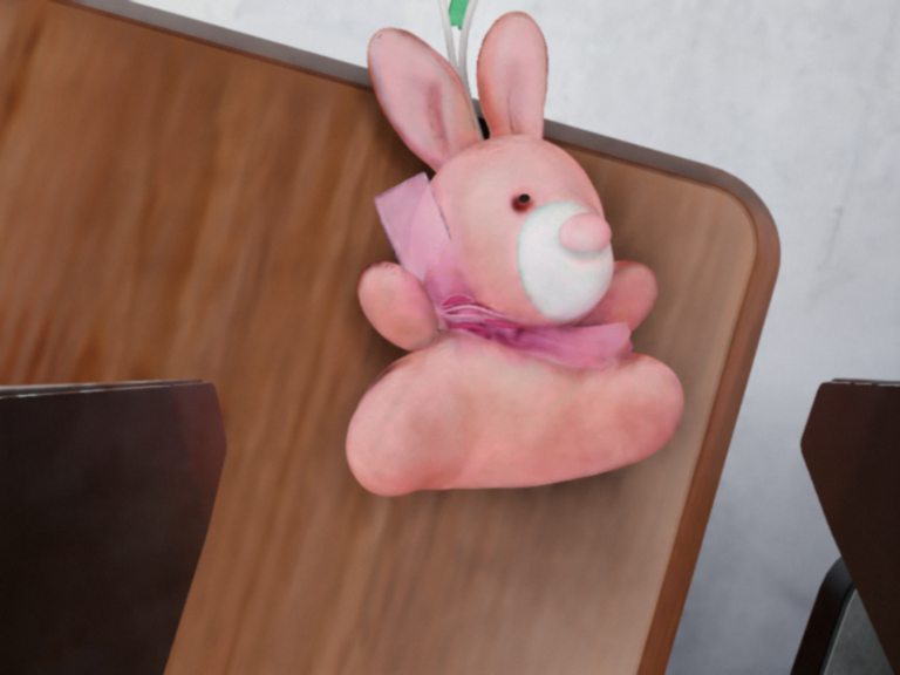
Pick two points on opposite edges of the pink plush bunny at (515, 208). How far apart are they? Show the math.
Actual span ≈ 8.7 cm
Edges: (515, 10), (515, 487)
Apparent span = 487 - 10 = 477 px
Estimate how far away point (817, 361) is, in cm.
93.3
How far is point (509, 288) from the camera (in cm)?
15.8
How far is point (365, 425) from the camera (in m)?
0.152
